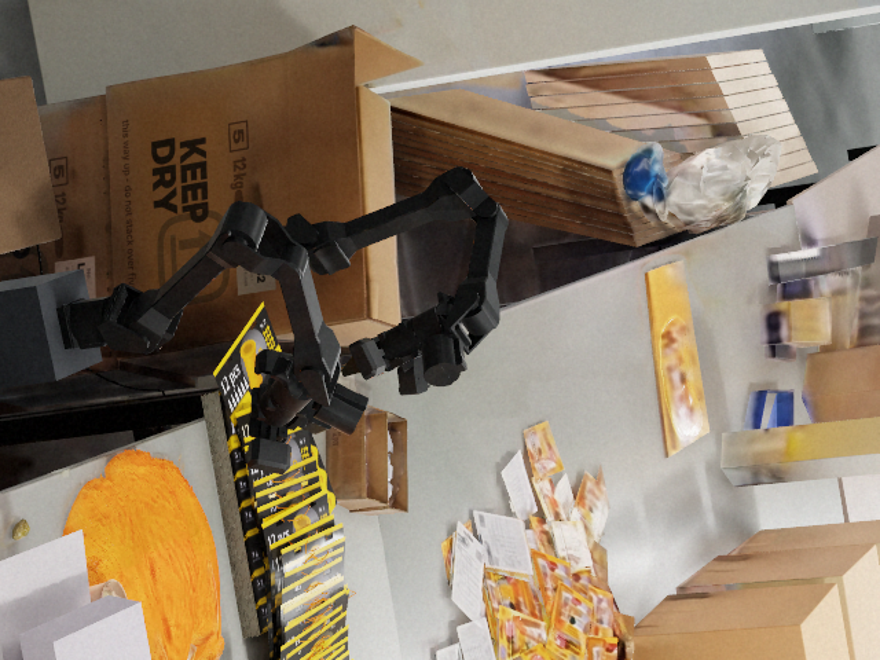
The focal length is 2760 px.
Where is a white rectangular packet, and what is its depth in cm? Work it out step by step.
Pixel: (470, 589)
Edge pixels: (464, 611), (468, 530)
Size in pixels = √((468 − 464)² + (611 − 530)²) = 81 px
True size ≈ 16.1 cm
Depth = focal length × true size ÷ size in pixels = 2760 × 16.1 ÷ 81 = 548.6 cm
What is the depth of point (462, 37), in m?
5.185
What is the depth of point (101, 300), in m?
3.972
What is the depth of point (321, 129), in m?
4.800
